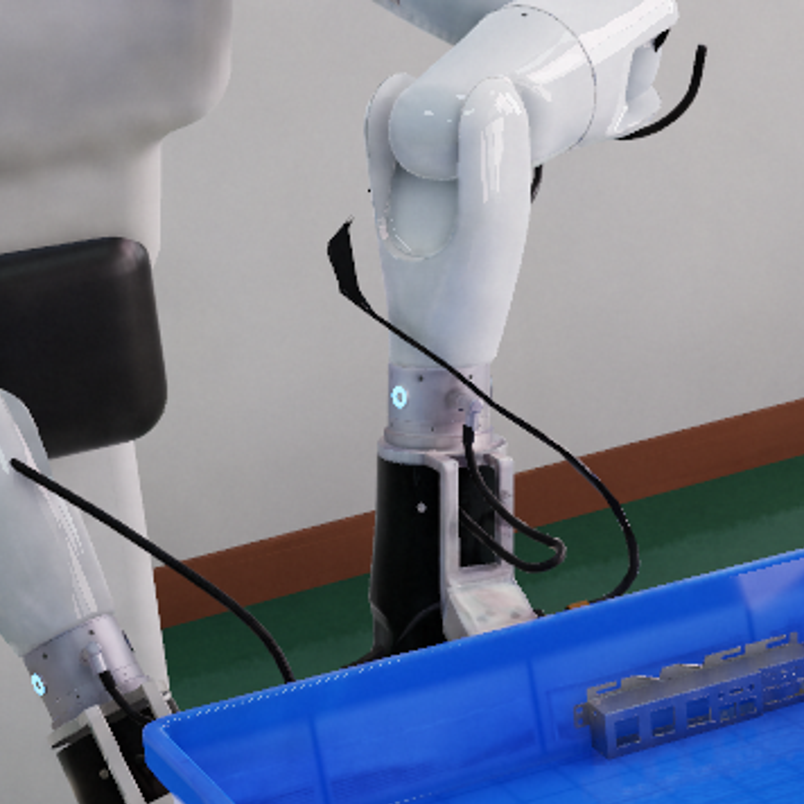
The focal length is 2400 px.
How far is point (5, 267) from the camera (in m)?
1.73
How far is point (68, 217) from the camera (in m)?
1.73
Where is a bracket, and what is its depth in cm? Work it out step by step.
Location: (798, 667)
Endpoints: (687, 664), (706, 731)
Size in pixels = sqrt((706 - 687)^2 + (731 - 664)^2) = 70 px
Physical size ≈ 3.7 cm
Distance = focal length * physical size / size in pixels = 2400 * 3.7 / 70 = 126.9 cm
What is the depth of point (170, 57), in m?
1.63
